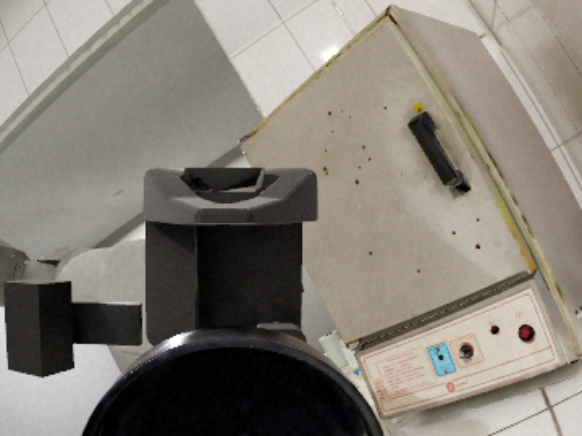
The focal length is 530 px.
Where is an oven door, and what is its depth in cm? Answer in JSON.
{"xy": [406, 168], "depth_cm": 67.1}
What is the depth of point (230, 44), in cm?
131.7
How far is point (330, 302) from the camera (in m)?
0.817
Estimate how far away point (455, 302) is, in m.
0.671
